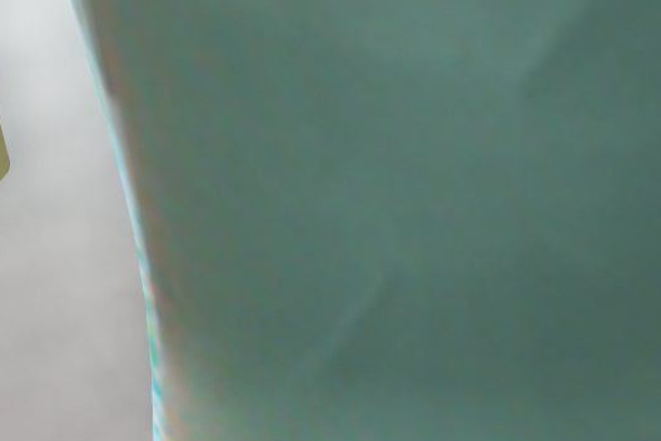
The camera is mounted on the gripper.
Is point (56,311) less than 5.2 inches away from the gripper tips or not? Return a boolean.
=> True
